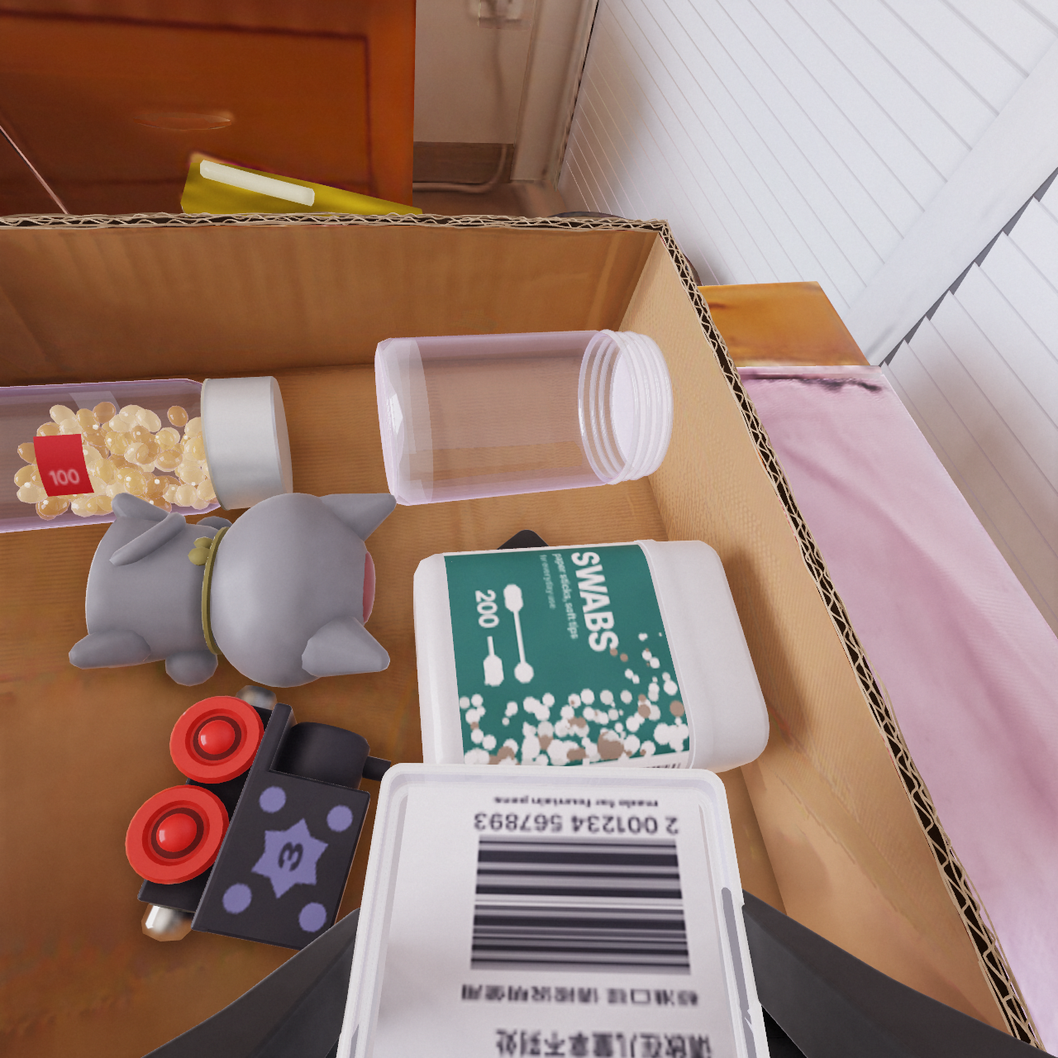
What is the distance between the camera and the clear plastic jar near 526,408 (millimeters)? It's roughly 194mm from the lens.
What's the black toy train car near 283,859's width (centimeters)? About 4.7cm.
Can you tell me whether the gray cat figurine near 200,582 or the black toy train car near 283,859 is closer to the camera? The black toy train car is closer.
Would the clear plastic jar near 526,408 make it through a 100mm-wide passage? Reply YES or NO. YES
